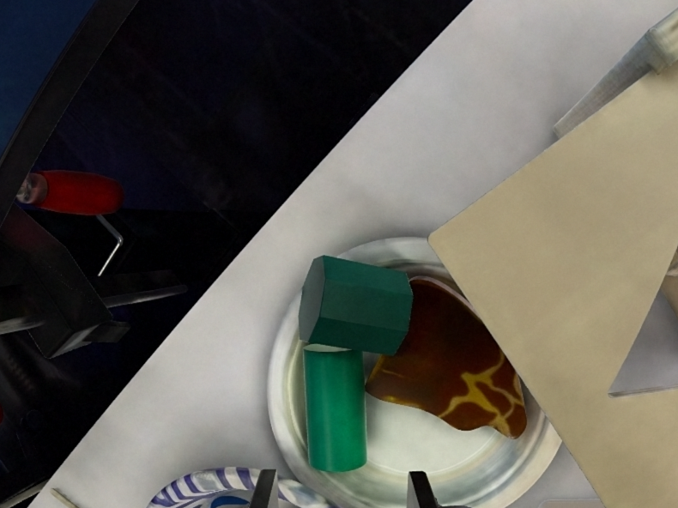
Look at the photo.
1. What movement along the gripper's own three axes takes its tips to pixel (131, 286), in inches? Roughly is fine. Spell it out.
left: four inches, up: three inches and forward: three inches
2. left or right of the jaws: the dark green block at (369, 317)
right
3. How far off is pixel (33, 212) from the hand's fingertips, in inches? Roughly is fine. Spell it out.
twelve inches
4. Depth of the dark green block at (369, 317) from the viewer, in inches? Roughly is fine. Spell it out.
nine inches
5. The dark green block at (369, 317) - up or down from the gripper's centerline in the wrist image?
up
